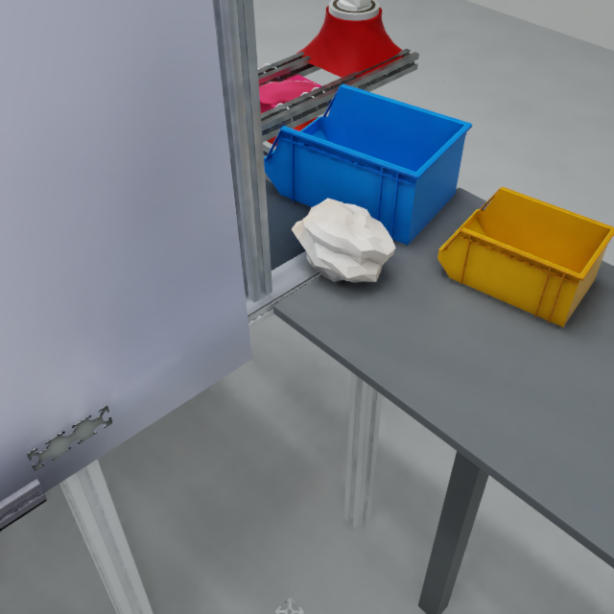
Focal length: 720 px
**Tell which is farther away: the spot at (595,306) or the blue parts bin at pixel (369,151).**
the blue parts bin at pixel (369,151)

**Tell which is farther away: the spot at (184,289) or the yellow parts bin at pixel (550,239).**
the yellow parts bin at pixel (550,239)

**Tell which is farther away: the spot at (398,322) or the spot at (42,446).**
the spot at (398,322)

